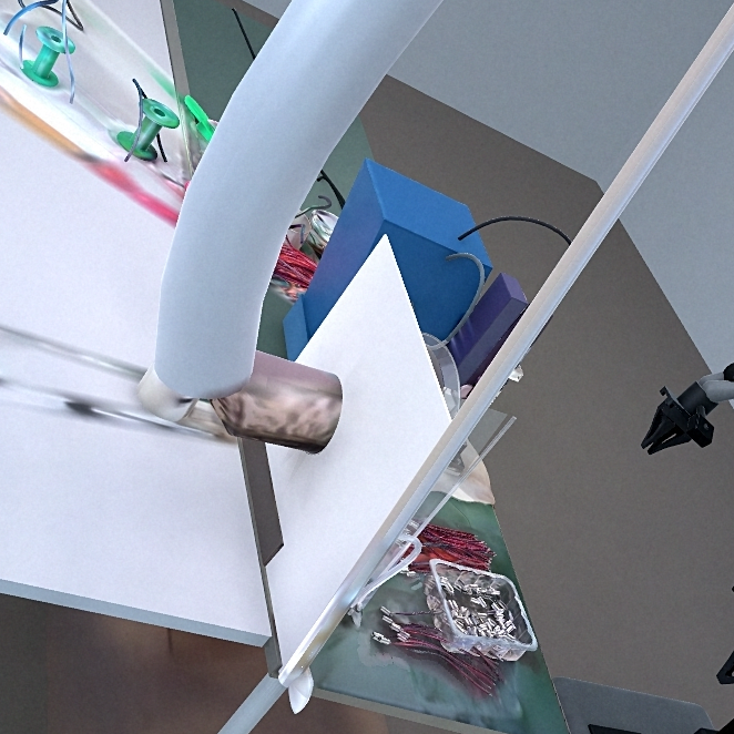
So is the green spool located at (47, 77) further from the camera than 1 meter, would you say? Reply YES or NO.

YES.

From where the camera sits, does pixel (456, 261) lie nearer than pixel (383, 473)? Reply YES or NO.

NO.

Estimate the distance between the camera and the clear plastic tray located at (442, 597). Round it. Reply in plain English.

It's roughly 1.5 meters from the lens.

How far are pixel (355, 204) and the green spool located at (47, 77) from each other? Round it. Reply in plain English.

Roughly 0.6 meters.

Estimate the true distance between pixel (502, 274) and the clear plastic tray located at (442, 597). Round it. Reply in plain English.

Straight line: 0.4 meters.

Find the depth of pixel (355, 204). Round it. Reply in plain English.

It's about 1.7 meters away.

